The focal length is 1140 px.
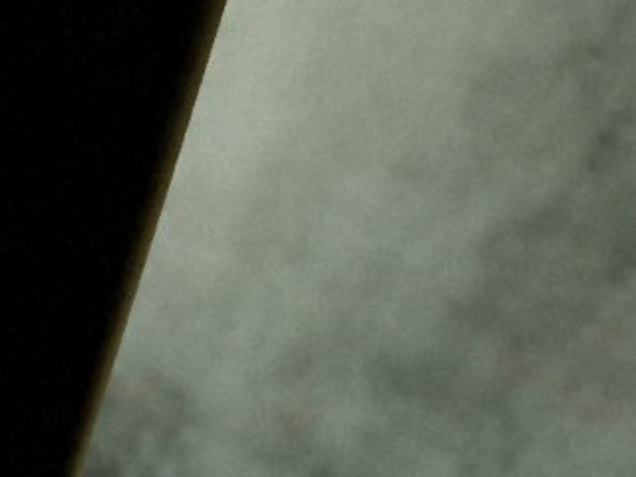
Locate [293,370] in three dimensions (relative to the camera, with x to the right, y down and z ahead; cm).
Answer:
(-2.9, 14.2, 125.1)

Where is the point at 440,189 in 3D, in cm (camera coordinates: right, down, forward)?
(10.4, -4.3, 108.7)

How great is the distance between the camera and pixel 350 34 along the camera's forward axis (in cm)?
103.9

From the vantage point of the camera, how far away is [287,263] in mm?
1183

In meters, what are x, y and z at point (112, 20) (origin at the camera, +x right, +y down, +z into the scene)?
(-0.144, -0.153, 0.797)

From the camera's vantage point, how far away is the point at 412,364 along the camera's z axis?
1.194m

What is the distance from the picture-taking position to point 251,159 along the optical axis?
1.136m

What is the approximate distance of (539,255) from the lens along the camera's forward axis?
1.088 meters

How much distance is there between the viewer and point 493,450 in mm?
1214

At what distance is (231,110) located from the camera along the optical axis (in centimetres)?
111.5

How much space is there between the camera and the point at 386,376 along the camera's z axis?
3.979 ft

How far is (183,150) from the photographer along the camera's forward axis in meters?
1.156
